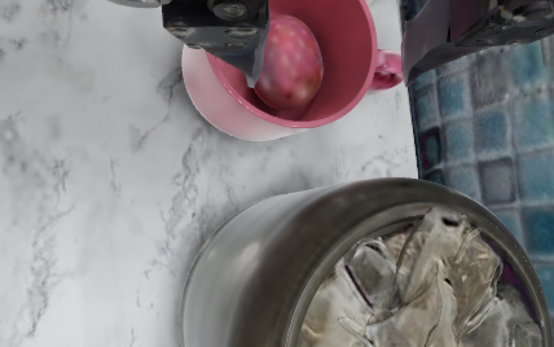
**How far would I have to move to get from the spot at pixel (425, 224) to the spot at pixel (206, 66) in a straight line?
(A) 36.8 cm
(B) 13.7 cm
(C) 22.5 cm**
(B)

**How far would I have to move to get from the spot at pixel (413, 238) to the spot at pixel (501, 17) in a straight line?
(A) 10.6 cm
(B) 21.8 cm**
(A)

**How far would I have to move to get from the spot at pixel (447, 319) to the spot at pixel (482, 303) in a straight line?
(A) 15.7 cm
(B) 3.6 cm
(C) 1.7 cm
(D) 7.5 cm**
(B)

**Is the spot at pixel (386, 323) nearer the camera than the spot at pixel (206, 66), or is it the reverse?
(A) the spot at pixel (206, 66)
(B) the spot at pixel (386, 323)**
(B)

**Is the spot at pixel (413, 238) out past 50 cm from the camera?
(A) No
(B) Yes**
(A)

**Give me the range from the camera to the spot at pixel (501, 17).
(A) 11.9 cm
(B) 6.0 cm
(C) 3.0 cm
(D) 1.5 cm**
(A)

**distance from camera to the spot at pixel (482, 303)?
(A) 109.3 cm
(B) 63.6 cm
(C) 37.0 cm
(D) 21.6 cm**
(D)

